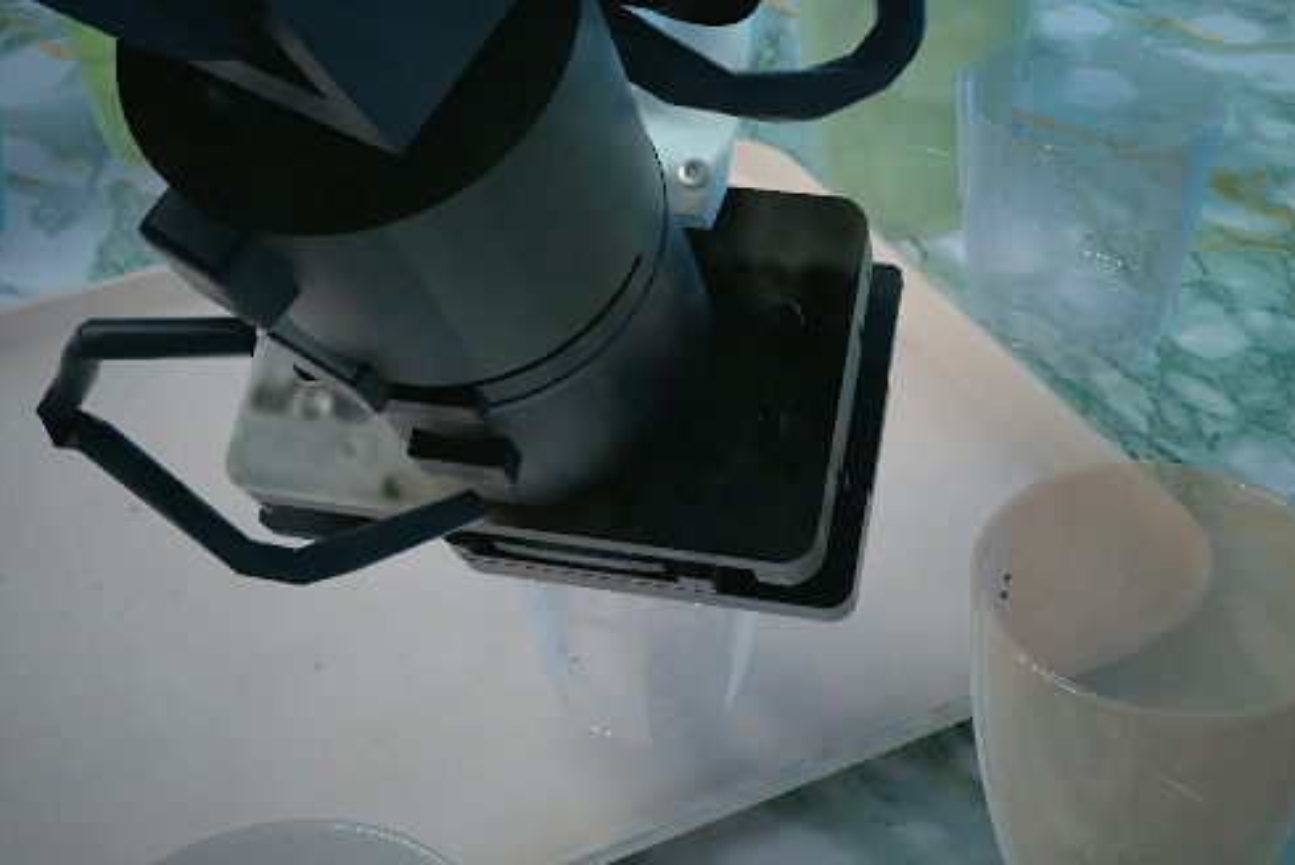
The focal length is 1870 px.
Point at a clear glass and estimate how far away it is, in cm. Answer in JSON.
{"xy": [1132, 165], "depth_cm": 48.7}
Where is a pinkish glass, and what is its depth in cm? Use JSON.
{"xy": [1195, 689], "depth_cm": 39.9}
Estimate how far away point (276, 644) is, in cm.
45.1
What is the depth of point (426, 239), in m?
0.215
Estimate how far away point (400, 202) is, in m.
0.211
